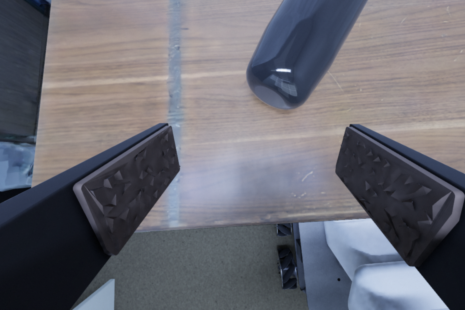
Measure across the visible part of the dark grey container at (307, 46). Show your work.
True size ≈ 8.5 cm
Opposite edges: (273, 14), (339, 51)
Size in the image = √((339 - 273)² + (51 - 14)²) = 76 px
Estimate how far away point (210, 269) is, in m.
1.03
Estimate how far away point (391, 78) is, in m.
0.25
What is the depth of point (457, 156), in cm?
23.6
